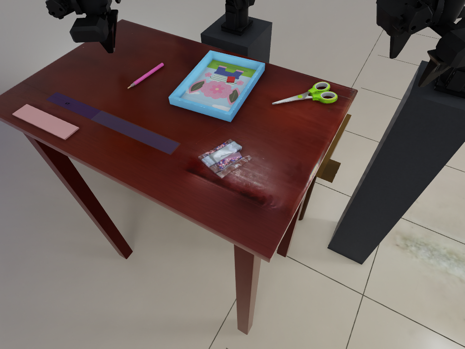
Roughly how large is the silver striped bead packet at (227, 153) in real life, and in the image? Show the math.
Actual size ≈ 7.3 cm
Endpoints: (206, 165), (241, 146)
Size in the image = √((241 - 206)² + (165 - 146)²) = 40 px
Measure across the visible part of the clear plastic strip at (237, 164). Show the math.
Actual size ≈ 6.8 cm
Endpoints: (218, 176), (251, 156)
Size in the image = √((251 - 218)² + (176 - 156)²) = 39 px
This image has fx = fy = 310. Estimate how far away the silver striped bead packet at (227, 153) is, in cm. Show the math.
Distance = focal length · actual size / size in the image = 310 · 7.3 / 40 = 56.6 cm
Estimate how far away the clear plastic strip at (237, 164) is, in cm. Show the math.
Distance = focal length · actual size / size in the image = 310 · 6.8 / 39 = 54.1 cm
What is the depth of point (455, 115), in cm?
62.0
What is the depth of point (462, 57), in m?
0.373
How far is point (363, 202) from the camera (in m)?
0.944
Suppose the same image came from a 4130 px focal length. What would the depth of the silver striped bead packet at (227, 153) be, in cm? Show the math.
Distance = focal length · actual size / size in the image = 4130 · 7.3 / 40 = 753.7 cm
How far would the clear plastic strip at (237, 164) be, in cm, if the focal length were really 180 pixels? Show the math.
Distance = focal length · actual size / size in the image = 180 · 6.8 / 39 = 31.4 cm
